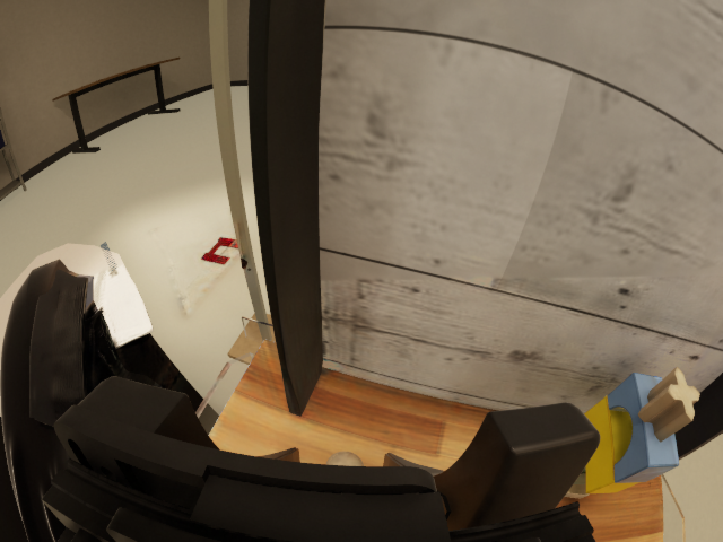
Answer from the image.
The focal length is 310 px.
The depth of the blue arch block at (644, 466) is 9 centimeters.
The camera is separated from the spot at (268, 422) by 20 centimeters.
Relative to the camera, the spot at (364, 409) sits at a depth of 22 centimeters.
The 3D distance between the blue arch block at (644, 466) and the spot at (598, 489) comes to 4 centimeters.
The distance between the lens and the wooden plus at (664, 414) is 10 centimeters.
